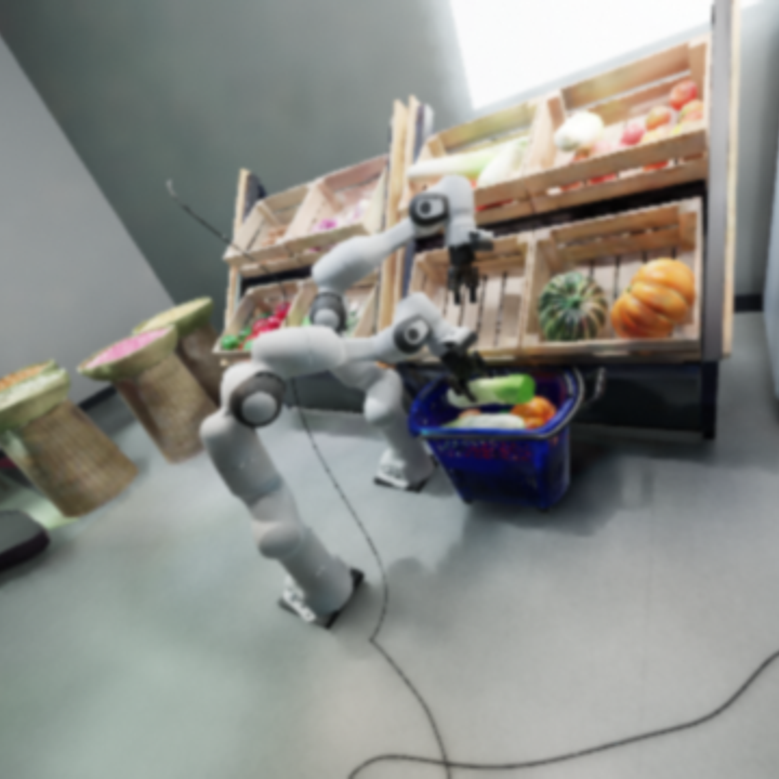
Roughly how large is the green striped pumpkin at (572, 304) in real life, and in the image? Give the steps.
Actual span ≈ 18.6 cm
Edges: (572, 272), (572, 341)
Span in the image = 341 − 272 = 69 px
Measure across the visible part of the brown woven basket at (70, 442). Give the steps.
Actual span ≈ 65.6 cm
Edges: (3, 392), (92, 511)
Span in the image = √((92 − 3)² + (511 − 392)²) = 149 px
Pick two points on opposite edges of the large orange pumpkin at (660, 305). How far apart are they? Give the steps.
Actual span ≈ 13.8 cm
Edges: (629, 285), (681, 319)
Span in the image = √((681 − 629)² + (319 − 285)²) = 62 px
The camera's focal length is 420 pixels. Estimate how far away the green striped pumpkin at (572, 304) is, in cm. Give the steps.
Distance from the camera = focal length × actual span ÷ span in the image = 420 × 18.6 ÷ 69 = 113.2 cm
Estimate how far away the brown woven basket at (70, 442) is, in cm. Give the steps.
Distance from the camera = focal length × actual span ÷ span in the image = 420 × 65.6 ÷ 149 = 184.9 cm
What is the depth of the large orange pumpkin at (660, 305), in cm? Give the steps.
Distance from the camera = focal length × actual span ÷ span in the image = 420 × 13.8 ÷ 62 = 93.5 cm
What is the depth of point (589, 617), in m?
0.96
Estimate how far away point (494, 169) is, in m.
1.23
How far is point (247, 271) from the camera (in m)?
1.97
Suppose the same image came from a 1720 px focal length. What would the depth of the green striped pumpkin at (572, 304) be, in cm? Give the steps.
Distance from the camera = focal length × actual span ÷ span in the image = 1720 × 18.6 ÷ 69 = 463.7 cm
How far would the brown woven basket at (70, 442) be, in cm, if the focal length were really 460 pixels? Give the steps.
Distance from the camera = focal length × actual span ÷ span in the image = 460 × 65.6 ÷ 149 = 202.5 cm
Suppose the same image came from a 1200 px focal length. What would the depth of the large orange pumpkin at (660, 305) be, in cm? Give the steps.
Distance from the camera = focal length × actual span ÷ span in the image = 1200 × 13.8 ÷ 62 = 267.1 cm
